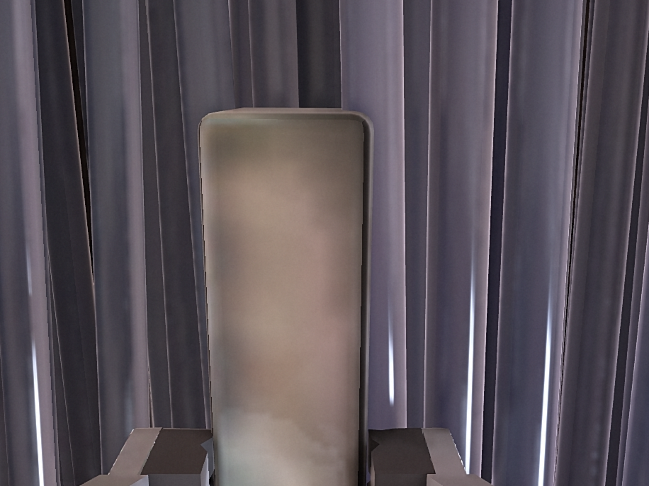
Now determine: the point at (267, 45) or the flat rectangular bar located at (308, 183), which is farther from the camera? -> The point at (267, 45)
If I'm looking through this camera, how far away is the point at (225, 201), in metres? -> 0.102 metres
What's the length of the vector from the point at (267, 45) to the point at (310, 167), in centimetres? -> 4.2 centimetres
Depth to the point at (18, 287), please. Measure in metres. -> 0.130 metres
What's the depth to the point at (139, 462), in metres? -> 0.105 metres
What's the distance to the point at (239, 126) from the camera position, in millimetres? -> 99 millimetres
